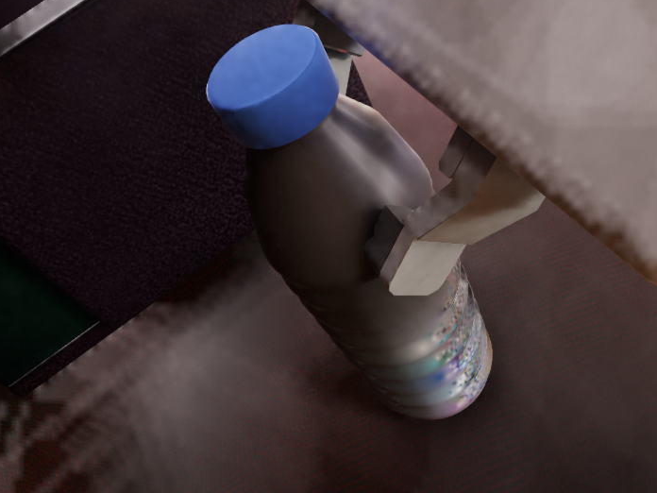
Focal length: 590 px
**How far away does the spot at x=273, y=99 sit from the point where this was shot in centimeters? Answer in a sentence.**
Judging by eye, the spot at x=273, y=99 is 12.9 cm from the camera.

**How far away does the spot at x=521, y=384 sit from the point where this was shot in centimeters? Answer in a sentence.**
The spot at x=521, y=384 has a depth from the camera of 25.7 cm.

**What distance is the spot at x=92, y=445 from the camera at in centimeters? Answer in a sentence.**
From where the picture was taken, the spot at x=92, y=445 is about 33.0 cm away.

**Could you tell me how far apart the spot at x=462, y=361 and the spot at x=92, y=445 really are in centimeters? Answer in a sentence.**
The segment joining the spot at x=462, y=361 and the spot at x=92, y=445 has a length of 22.4 cm.

